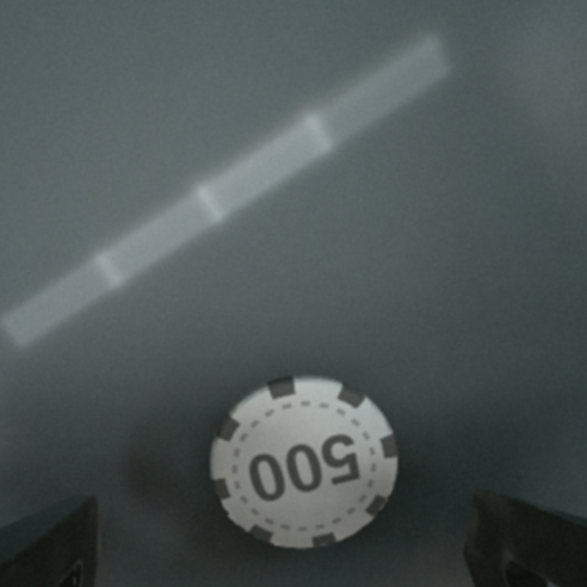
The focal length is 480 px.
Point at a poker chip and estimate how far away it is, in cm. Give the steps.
Location: (327, 450)
Edge pixels: (210, 461), (397, 461)
Apparent size = 397 - 210 = 187 px
Actual size ~ 3.9 cm
Distance = focal length * actual size / apparent size = 480 * 3.9 / 187 = 10.0 cm
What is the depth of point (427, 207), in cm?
9.1
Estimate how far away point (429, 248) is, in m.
0.093
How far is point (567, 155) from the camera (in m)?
0.088
